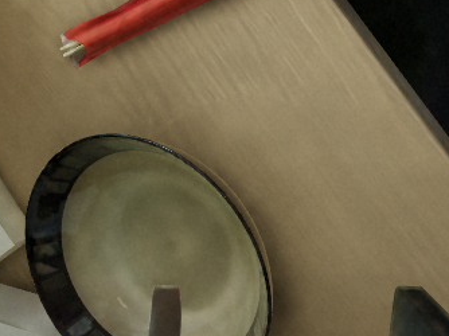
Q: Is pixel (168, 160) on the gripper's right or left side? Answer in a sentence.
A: Aligning the TCP with pixel (168, 160) requires a shift to the left.
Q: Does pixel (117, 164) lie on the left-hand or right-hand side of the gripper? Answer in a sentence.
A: The lateral correction needed for pixel (117, 164) is to the left.
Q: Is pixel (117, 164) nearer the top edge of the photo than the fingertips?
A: Yes.
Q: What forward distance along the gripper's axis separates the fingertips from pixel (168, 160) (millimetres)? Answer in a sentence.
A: To be level with pixel (168, 160), the gripper must still advance 250 millimetres.
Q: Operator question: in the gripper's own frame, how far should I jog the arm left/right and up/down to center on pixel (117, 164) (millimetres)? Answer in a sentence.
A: To center pixel (117, 164) on the tool axis, the gripper moves 72 millimetres to the left and 16 millimetres down.
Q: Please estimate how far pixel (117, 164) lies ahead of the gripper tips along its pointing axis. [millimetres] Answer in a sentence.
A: The approach-axis offset between the TCP and pixel (117, 164) is 276 millimetres.
